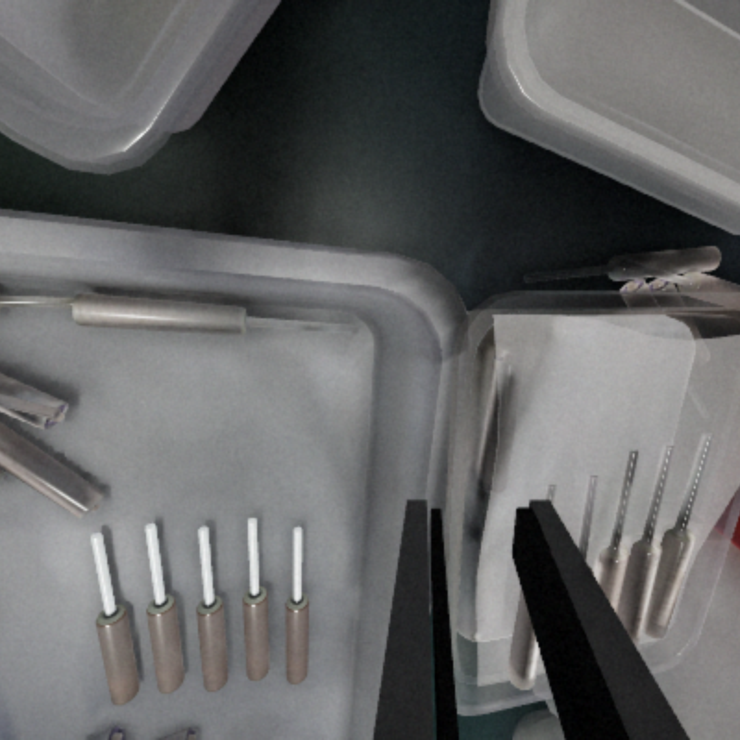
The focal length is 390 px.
**Question:** Required end-effector translation to the grey cylinder near [219, 320]? I need it in meters.
**Answer:** Left: 0.080 metres, up: 0.030 metres, forward: 0.065 metres

**Question:** Which way should the end effector shift to line up with the metal cylinder near [32, 459], left or right?
**Answer:** Left

**Question:** How big is the sideways gap from the hand to the flat white packet near [689, 389], and which way? I need it in meters.
**Answer:** Right: 0.073 metres

**Question:** Forward gap along the gripper's pointing direction between gripper tips and the flat white packet near [689, 389]? I need it in meters.
**Answer:** ~0.049 metres

**Question:** How far does the spot at pixel [206, 591] sit to either side of the jaws? I need it in meters.
**Answer:** Left: 0.104 metres

**Question:** I need to line up with the spot at pixel [444, 456]. How far sideways? I need it in meters.
**Answer:** Left: 0.004 metres

**Question:** vertical offset of the spot at pixel [206, 591] from the tool axis in the end effector's frame? I need it in meters.
**Answer:** Down: 0.088 metres

